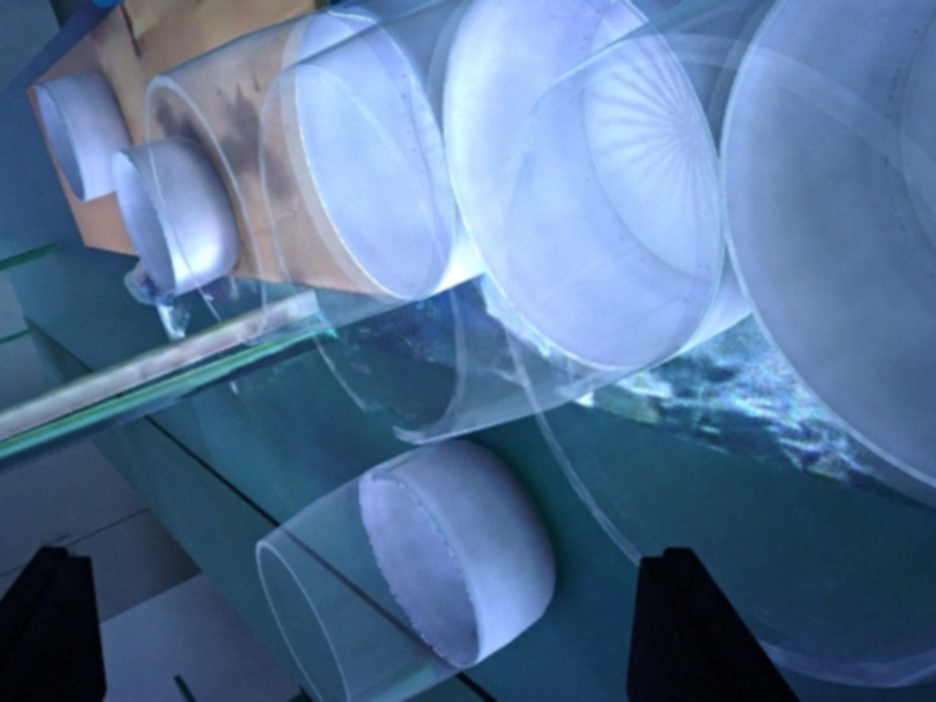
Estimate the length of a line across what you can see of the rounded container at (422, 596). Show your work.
Physical size: about 15.2 cm
Endpoints: (360, 476), (461, 670)
Size in pixels = sqrt((461 - 360)^2 + (670 - 476)^2) = 219 px
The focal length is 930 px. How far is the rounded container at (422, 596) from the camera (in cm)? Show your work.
Distance = focal length * physical size / size in pixels = 930 * 15.2 / 219 = 64.5 cm
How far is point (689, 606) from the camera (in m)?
0.112
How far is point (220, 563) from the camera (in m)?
1.936
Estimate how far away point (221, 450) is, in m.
1.538
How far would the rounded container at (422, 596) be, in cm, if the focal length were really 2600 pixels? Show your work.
Distance = focal length * physical size / size in pixels = 2600 * 15.2 / 219 = 180.5 cm
